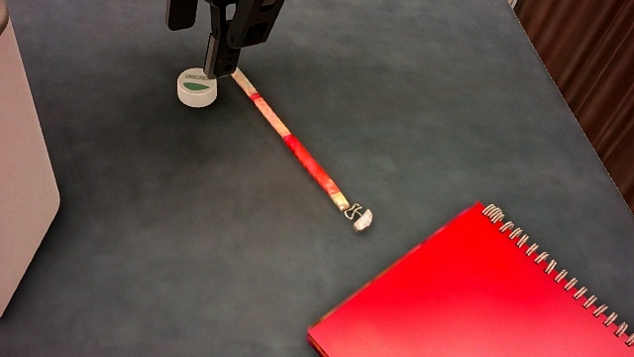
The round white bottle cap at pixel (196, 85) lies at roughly 0.498 m from the camera.
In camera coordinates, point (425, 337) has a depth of 0.397 m.
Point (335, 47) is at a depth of 0.568 m.
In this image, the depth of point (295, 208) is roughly 0.457 m.
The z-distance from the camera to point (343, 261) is 0.436 m.
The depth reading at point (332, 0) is 0.608 m.
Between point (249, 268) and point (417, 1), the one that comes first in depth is point (249, 268).
